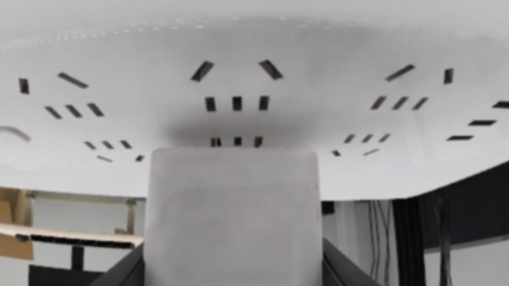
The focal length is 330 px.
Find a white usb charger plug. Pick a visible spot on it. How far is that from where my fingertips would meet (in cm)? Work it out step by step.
Where the fingertips would meet: pixel (233, 255), depth ≈ 9.7 cm
White usb charger plug: pixel (204, 203), depth ≈ 8.0 cm
Ahead = object depth - fingertip depth = 8.0 - 9.7 = -1.7 cm
Right of the fingertips ≈ -0.6 cm
Down from the fingertips ≈ -2.0 cm
Distance = √(ahead² + right² + down²) = √((-1.7)² + (-0.6)² + (-2.0)²) = 2.7 cm
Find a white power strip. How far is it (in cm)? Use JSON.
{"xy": [373, 56], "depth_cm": 5.9}
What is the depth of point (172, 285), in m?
0.07
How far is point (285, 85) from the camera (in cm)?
7.0
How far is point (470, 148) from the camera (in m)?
0.12
